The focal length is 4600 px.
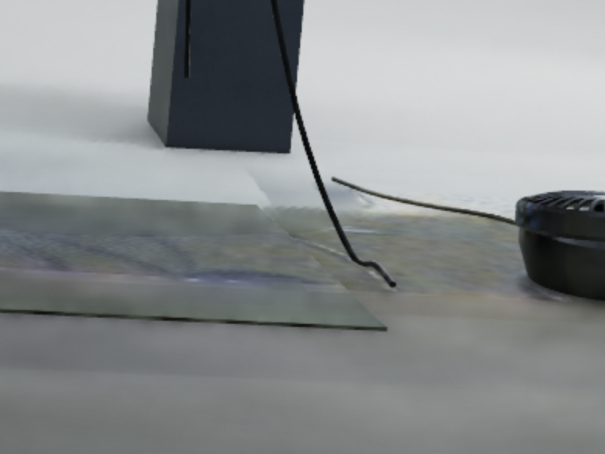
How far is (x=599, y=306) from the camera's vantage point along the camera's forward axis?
4.558 metres

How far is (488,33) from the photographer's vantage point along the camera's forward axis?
19.576 ft

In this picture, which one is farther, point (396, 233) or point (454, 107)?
point (454, 107)

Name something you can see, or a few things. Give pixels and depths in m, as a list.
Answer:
- flat rectangular sheet [33,264]: 4.496 m
- floor fan [554,225]: 4.566 m

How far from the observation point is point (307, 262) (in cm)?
460.7

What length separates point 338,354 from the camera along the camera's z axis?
427.9 centimetres

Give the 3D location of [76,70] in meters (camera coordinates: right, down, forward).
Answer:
(-0.268, -0.186, 5.476)

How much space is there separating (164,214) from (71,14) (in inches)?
43.56

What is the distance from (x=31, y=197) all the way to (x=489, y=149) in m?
0.685

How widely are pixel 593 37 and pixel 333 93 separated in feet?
2.071

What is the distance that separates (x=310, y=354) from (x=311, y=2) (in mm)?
1846

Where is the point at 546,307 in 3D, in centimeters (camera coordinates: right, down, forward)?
(24.1, 7.9, 453.1)

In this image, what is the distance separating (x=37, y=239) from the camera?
4.599 metres

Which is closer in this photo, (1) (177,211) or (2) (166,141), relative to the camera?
(1) (177,211)

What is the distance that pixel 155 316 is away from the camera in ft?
14.234

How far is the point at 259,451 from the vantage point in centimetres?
393.0

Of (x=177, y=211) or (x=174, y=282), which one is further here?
(x=177, y=211)

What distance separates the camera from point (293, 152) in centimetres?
513.4
